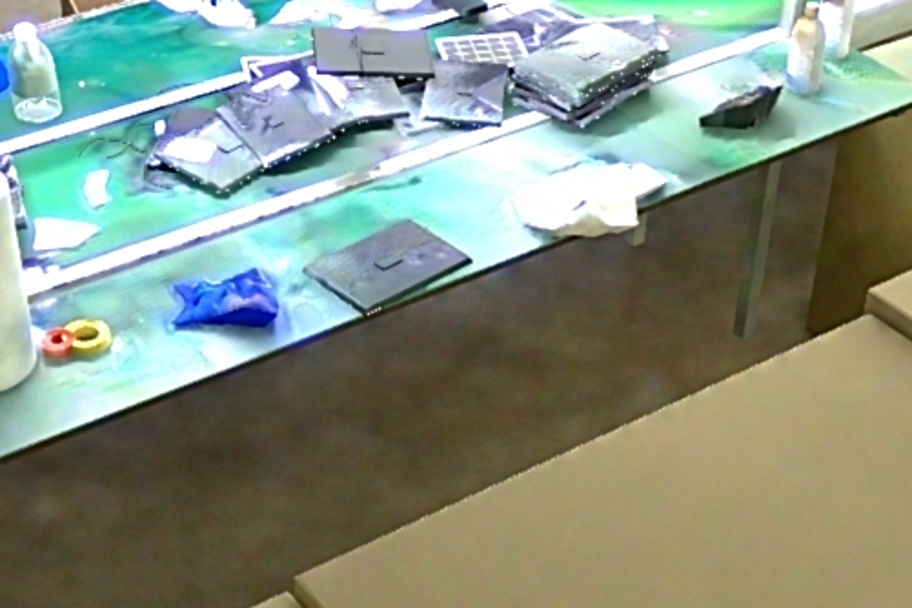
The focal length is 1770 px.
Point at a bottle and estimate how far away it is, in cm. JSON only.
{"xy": [800, 77], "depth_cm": 342.3}
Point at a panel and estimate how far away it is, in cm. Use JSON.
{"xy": [277, 126], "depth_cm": 326.0}
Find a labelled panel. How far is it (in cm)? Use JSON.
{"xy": [212, 152], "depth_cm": 321.7}
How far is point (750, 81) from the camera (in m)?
3.491
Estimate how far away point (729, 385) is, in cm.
219.5
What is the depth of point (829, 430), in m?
2.127
